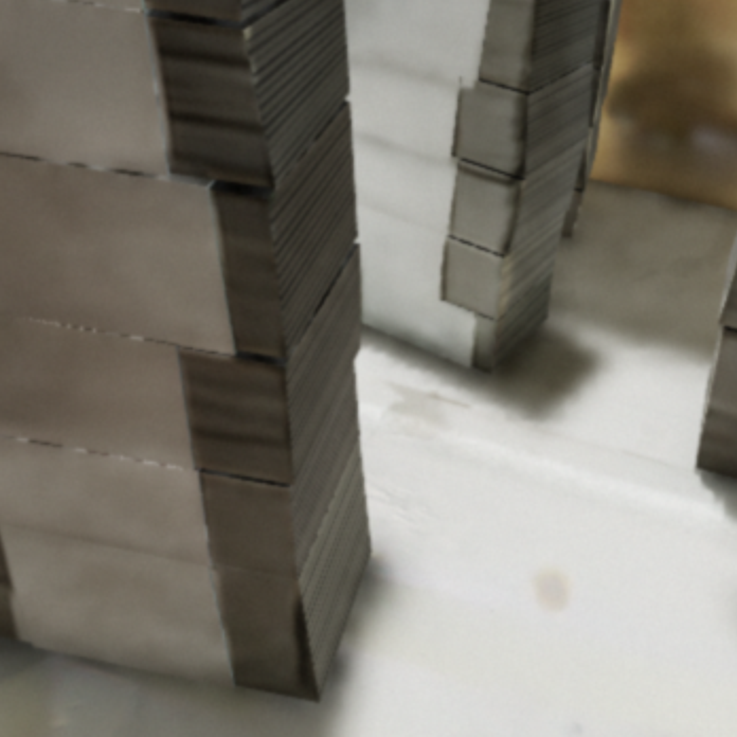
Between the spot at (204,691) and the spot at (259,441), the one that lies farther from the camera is the spot at (204,691).
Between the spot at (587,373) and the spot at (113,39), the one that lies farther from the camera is the spot at (587,373).
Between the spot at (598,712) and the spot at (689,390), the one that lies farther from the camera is the spot at (689,390).
